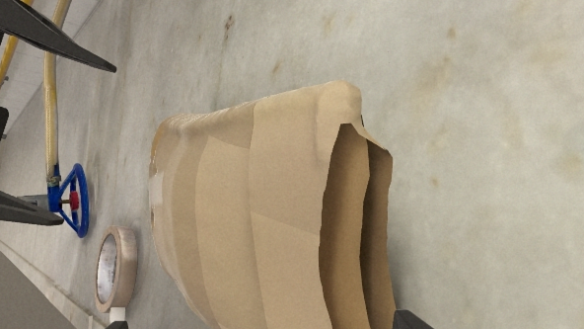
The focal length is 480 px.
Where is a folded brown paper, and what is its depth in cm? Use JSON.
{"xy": [309, 192], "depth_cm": 14.7}
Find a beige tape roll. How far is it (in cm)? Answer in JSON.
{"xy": [117, 240], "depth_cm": 52.2}
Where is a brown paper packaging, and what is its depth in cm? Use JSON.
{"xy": [207, 220], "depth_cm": 20.9}
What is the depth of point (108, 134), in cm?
71.2
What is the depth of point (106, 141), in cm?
71.6
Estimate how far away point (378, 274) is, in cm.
16.7
